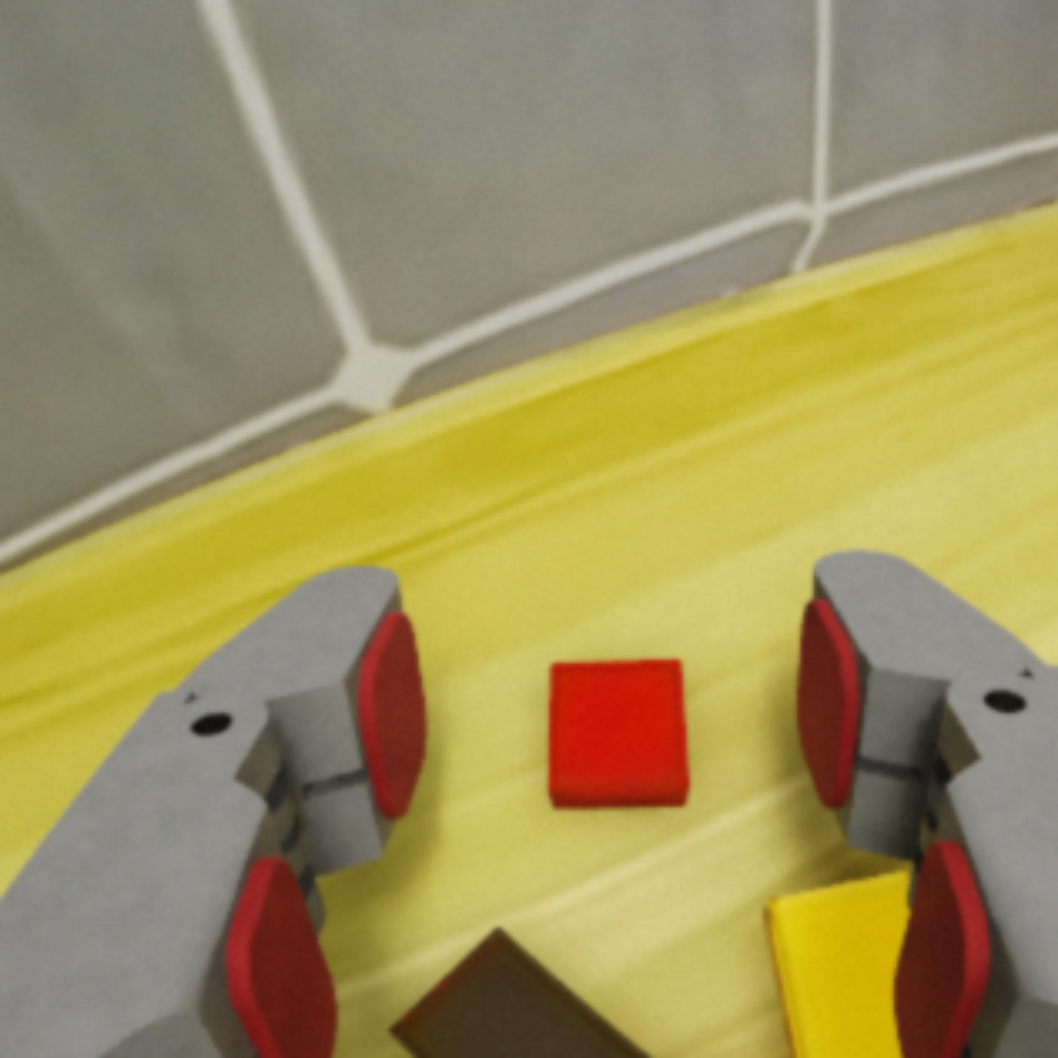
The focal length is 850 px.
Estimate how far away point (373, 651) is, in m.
0.127
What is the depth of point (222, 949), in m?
0.069
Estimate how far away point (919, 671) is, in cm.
11.2
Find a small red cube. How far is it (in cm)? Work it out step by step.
Pixel: (600, 731)
Endpoints: (617, 660), (617, 809)
Apparent span = 809 - 660 = 149 px
Actual span ~ 3.2 cm
Depth = focal length * actual span / apparent span = 850 * 3.2 / 149 = 18.3 cm
